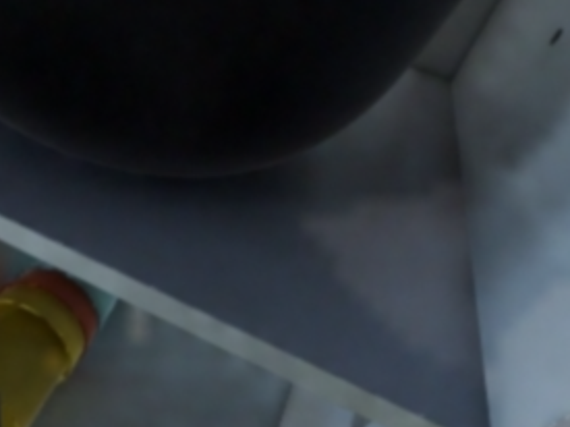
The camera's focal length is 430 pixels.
Operator: distance camera pixel (285, 388)
Use centimeters. Leave out the unit.
Robot: 36.2
Operator: Distance of the orange cup at (38, 276) from the lens, in centimeters? Leave out the unit.
Robot: 27.4
Operator: What's the distance between the orange cup at (38, 276) and pixel (347, 79), in centimeters? Leave out the unit.
Robot: 27.0
Operator: Can you tell how far pixel (291, 241) is from the camera, in centimeters? Leave out the unit.
Robot: 12.1
Operator: 3 centimeters — is pixel (146, 48) closer than that to the camera? Reply YES or NO.
Robot: NO
